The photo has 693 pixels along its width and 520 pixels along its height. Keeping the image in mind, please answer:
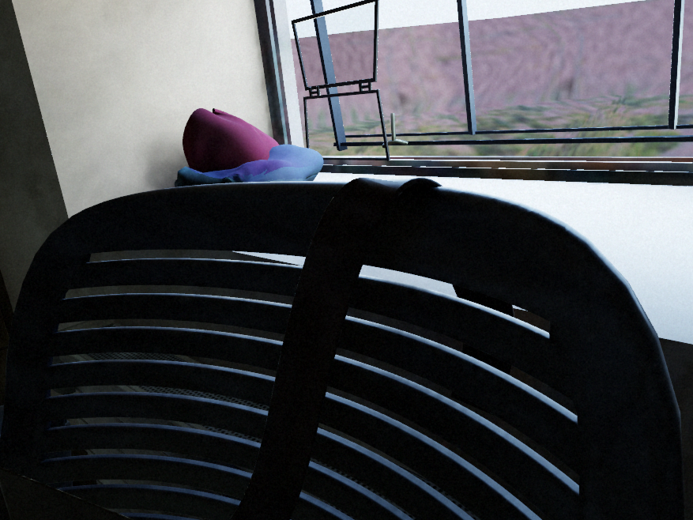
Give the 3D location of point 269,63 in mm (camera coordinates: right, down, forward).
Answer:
(-172, -442, 1205)

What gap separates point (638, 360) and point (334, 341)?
153 millimetres

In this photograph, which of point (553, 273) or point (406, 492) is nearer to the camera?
point (553, 273)

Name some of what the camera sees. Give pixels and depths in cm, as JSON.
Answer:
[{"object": "dark brown belt", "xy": [286, 434], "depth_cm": 30.5}]

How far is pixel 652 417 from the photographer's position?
0.175m

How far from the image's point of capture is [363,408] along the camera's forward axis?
31.8 centimetres

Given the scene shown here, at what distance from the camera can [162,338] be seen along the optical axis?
0.402 m

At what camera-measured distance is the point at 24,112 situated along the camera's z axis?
37.52 inches

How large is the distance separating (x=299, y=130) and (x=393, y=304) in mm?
1019

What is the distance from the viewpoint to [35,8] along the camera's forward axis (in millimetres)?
875

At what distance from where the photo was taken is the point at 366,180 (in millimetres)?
293

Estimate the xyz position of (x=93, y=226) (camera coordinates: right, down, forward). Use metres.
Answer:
(-0.194, -0.026, 0.416)

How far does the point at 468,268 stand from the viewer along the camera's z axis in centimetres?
26.1

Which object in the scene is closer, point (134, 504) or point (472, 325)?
point (472, 325)

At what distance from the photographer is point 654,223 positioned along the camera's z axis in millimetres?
551

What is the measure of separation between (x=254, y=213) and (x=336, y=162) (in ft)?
2.653

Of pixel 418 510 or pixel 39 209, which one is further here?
pixel 39 209

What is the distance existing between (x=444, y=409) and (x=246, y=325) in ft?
0.533
